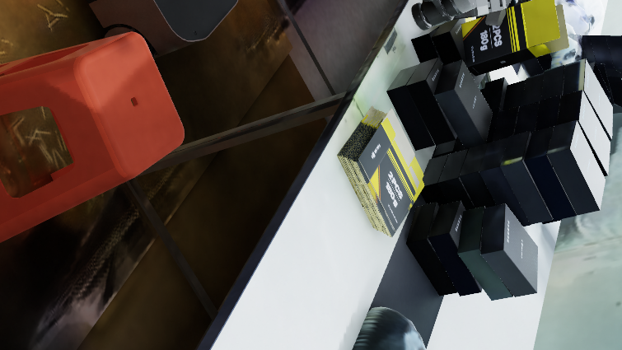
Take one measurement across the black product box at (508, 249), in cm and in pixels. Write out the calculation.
Physical span: about 19.7 cm
Edge pixels: (482, 215), (537, 287)
Span in pixels = sqrt((537 - 482)^2 + (287 - 215)^2) = 91 px
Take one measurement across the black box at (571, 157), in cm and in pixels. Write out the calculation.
Physical span: about 21.1 cm
Edge pixels: (556, 125), (597, 210)
Span in pixels = sqrt((597 - 556)^2 + (210 - 125)^2) = 94 px
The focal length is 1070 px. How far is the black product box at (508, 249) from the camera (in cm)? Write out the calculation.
Distance from the camera = focal length * physical span / span in pixels = 1070 * 19.7 / 91 = 231.6 cm
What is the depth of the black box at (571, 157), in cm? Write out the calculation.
Distance from the camera = focal length * physical span / span in pixels = 1070 * 21.1 / 94 = 240.2 cm
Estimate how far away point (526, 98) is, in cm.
267.7
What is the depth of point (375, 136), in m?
2.358
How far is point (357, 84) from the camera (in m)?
2.486
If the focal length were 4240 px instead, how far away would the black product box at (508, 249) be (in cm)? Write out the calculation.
Distance from the camera = focal length * physical span / span in pixels = 4240 * 19.7 / 91 = 917.9 cm
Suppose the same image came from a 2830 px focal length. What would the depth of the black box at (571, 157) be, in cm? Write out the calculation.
Distance from the camera = focal length * physical span / span in pixels = 2830 * 21.1 / 94 = 635.2 cm
